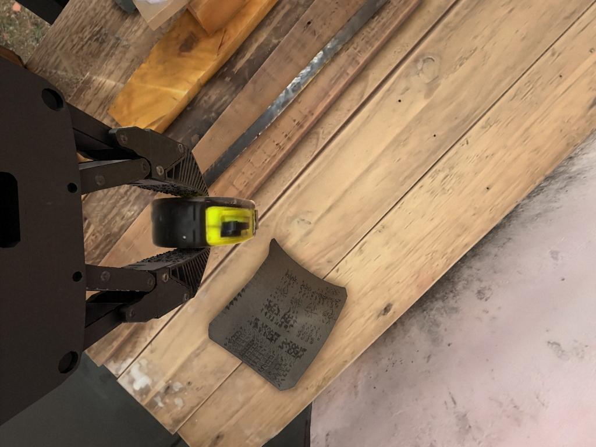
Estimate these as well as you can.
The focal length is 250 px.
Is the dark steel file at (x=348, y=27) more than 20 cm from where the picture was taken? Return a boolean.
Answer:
true
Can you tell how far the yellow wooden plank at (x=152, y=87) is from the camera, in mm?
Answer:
approximately 273 mm
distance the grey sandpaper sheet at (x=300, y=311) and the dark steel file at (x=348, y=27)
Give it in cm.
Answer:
approximately 30.4 cm
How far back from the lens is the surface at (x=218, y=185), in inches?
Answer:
approximately 10.7 in
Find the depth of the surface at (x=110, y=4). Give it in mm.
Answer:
approximately 289 mm
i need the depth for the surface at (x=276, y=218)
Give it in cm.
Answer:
approximately 28.6 cm
